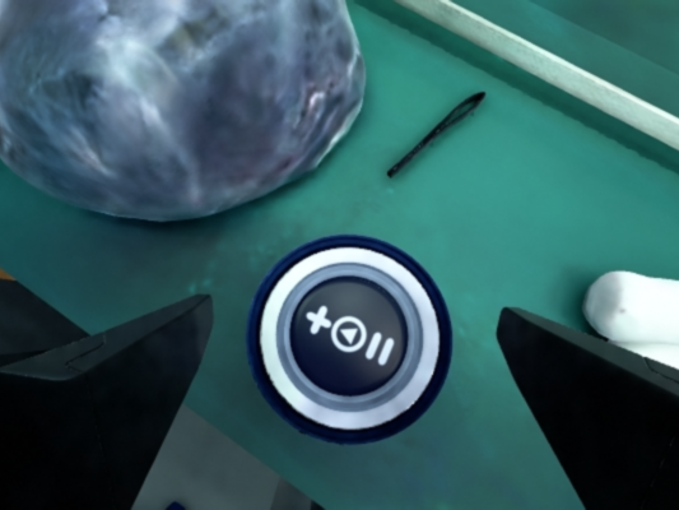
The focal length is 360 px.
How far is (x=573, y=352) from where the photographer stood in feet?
0.27

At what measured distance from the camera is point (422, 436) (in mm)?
233

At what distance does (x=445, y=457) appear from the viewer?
232 millimetres

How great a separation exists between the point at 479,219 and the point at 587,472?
7.83 inches

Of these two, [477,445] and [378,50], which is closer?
[477,445]

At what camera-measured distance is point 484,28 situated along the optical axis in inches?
9.81

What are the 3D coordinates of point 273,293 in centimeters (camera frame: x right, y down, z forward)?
(-2.7, 1.6, 14.6)

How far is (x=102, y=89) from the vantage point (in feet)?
0.47

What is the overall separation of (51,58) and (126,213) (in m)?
0.09

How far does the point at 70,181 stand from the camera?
0.19 meters

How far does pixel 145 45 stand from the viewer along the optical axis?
146mm

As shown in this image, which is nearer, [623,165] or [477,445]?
[477,445]

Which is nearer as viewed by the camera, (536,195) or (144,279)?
(144,279)

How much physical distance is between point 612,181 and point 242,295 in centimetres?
26.9

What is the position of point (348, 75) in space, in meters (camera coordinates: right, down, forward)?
(0.005, -0.109, 0.223)

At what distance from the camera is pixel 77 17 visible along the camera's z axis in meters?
0.15

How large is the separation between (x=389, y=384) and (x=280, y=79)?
159 millimetres
